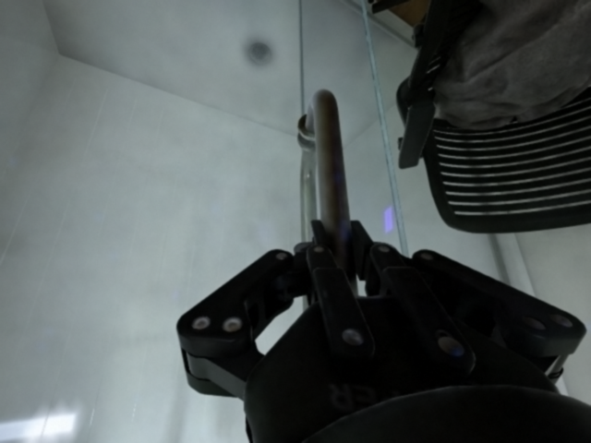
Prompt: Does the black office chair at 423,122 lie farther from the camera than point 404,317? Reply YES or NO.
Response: YES

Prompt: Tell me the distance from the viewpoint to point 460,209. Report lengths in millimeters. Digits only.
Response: 688

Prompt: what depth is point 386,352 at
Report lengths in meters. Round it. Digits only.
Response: 0.08

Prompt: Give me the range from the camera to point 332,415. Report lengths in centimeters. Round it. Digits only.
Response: 6

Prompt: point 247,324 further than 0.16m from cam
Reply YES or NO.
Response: NO

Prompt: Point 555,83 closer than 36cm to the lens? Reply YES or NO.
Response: NO

